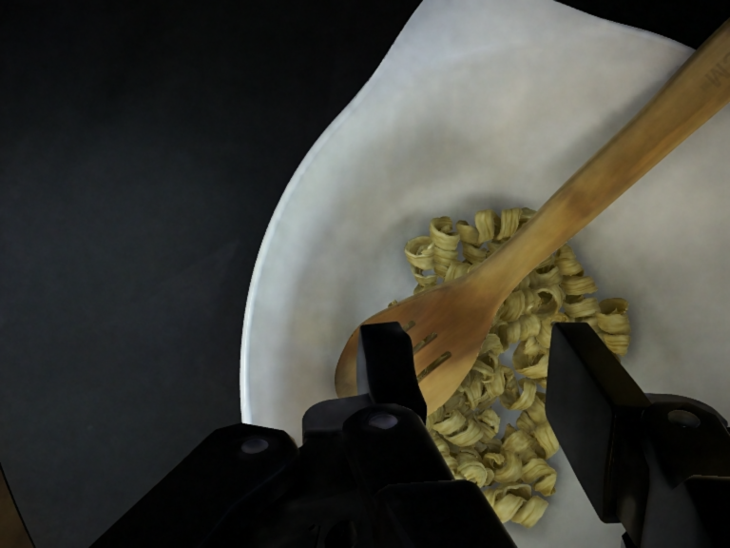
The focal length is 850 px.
### you're the gripper. is the wooden spoon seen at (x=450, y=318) less than 400 mm from your fingertips?
yes

### Before grasping pixel (x=317, y=45), should you move the gripper right?
no

### Gripper needs to face pixel (x=658, y=57). What's the shift across and up/down?
118 mm right / 38 mm up

### I'm teleoperating. How do I nudge the gripper in its own frame to get to pixel (x=591, y=75)?
96 mm right / 28 mm up / 228 mm forward

### Relative to the claw's center line in the wrist camera, how far up or down is pixel (x=317, y=45)?
31 mm up

### Need depth of pixel (x=317, y=45) from the camera.
roughly 488 mm

### Compute the depth of pixel (x=658, y=57) in camera coordinates.
roughly 360 mm

